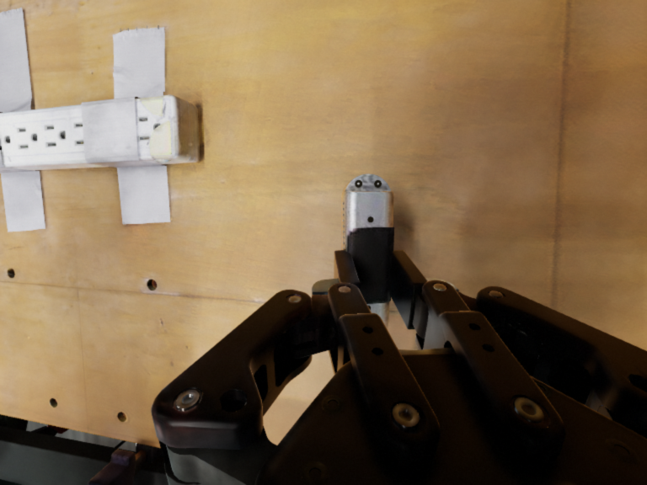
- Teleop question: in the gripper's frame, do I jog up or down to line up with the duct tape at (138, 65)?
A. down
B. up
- B
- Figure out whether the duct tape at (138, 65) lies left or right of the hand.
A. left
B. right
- A
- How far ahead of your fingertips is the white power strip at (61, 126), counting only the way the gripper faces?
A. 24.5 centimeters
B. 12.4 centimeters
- B
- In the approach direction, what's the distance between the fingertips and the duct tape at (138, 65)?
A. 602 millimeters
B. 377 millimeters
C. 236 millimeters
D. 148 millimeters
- D
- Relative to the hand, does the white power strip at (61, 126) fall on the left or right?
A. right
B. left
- B
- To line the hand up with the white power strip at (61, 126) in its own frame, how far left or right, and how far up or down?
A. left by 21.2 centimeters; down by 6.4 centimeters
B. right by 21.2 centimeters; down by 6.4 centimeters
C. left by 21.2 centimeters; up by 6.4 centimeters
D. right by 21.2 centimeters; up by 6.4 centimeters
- C
